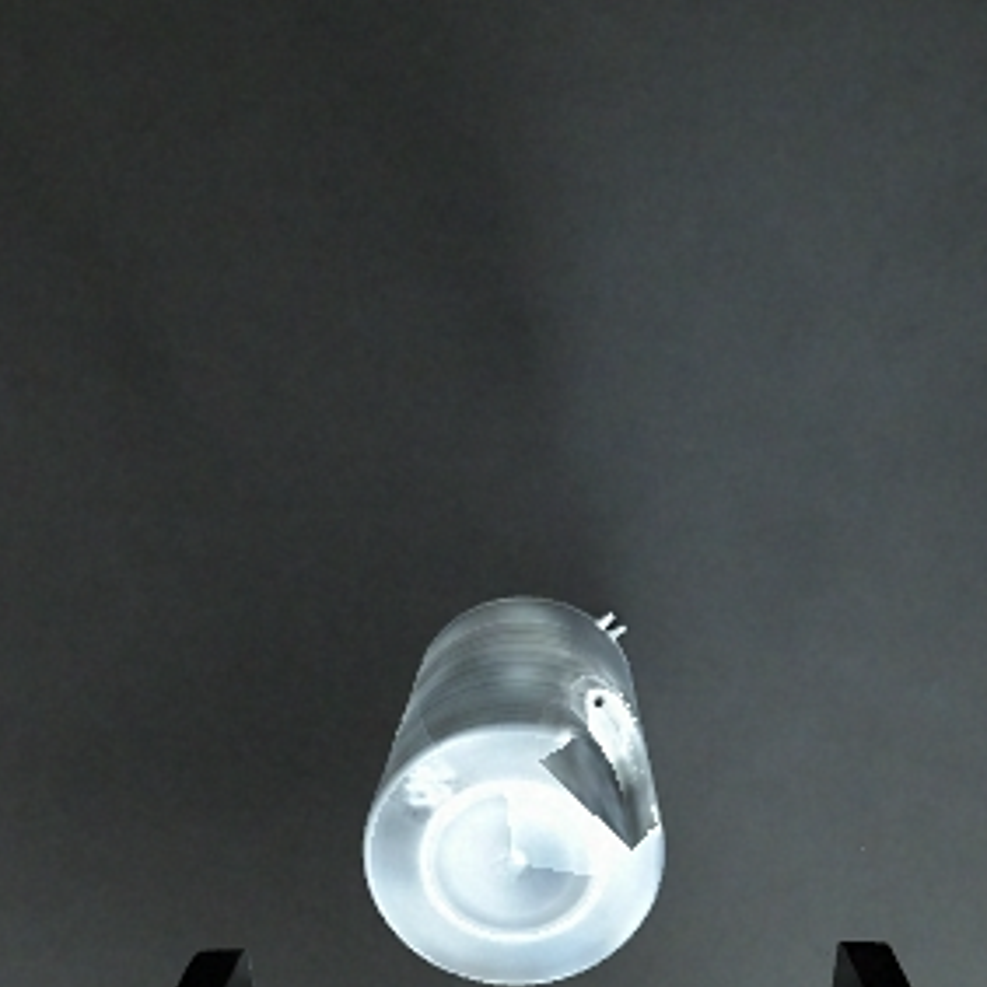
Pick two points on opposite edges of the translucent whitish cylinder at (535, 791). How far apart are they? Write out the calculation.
Real size ≈ 5.5 cm
Opposite edges: (378, 791), (653, 791)
Size in the image = 653 − 378 = 275 px
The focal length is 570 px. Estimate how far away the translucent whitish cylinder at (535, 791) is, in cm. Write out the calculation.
Distance = focal length × real size / size in the image = 570 × 5.5 / 275 = 11.4 cm
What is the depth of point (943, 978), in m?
0.17
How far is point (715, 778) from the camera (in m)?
0.16
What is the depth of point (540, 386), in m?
0.14
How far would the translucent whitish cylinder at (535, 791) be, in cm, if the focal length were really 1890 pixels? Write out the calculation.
Distance = focal length × real size / size in the image = 1890 × 5.5 / 275 = 37.8 cm
